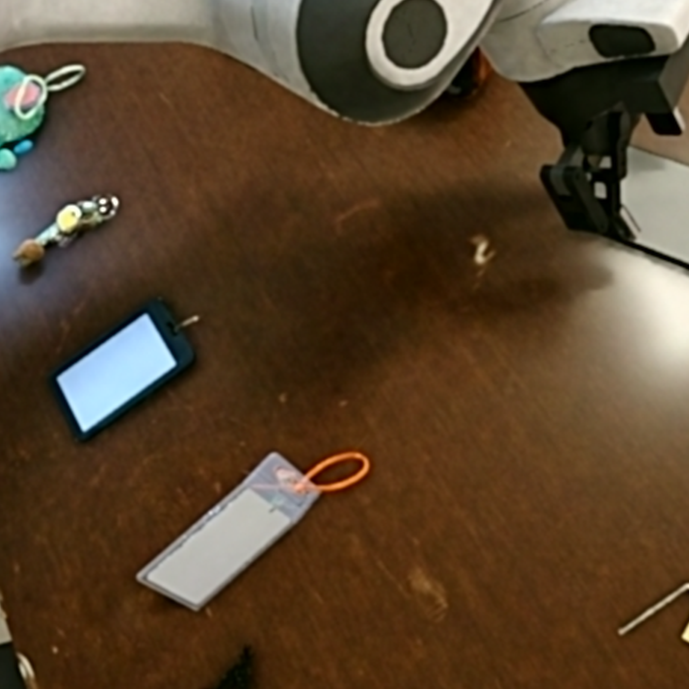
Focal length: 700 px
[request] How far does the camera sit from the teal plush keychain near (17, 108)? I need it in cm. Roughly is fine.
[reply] 62
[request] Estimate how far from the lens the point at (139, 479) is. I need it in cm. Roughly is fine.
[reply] 56
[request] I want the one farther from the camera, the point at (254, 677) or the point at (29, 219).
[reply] point at (29, 219)
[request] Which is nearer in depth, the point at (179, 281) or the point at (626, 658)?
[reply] point at (626, 658)
